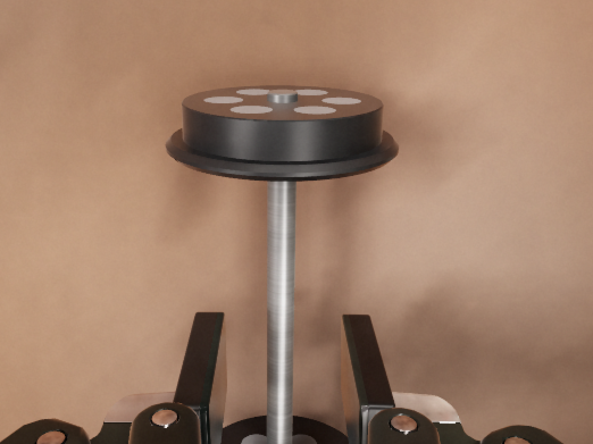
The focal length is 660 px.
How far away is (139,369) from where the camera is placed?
0.206 m

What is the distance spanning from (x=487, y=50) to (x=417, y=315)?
0.262 ft

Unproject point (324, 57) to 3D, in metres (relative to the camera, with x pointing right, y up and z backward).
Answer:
(0.007, 0.044, -0.174)

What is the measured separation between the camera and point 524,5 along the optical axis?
0.171 m

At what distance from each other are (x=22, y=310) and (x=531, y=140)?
0.513ft

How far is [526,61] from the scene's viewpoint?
0.176 meters

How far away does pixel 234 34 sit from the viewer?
6.75 inches

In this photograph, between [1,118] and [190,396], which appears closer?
[190,396]

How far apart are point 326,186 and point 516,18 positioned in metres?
0.067

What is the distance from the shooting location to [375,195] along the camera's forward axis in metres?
0.188

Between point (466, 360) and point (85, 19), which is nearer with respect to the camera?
point (85, 19)

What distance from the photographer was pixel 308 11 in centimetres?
17.0

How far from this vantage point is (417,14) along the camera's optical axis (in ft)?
0.561

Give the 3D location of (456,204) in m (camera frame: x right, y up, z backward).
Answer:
(0.046, 0.005, -0.190)

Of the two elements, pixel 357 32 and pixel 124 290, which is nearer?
pixel 357 32

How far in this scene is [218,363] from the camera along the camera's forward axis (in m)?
0.141

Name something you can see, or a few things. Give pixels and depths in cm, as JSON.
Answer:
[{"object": "black wheelset", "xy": [274, 145], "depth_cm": 13.1}]

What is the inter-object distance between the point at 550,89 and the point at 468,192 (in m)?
0.035
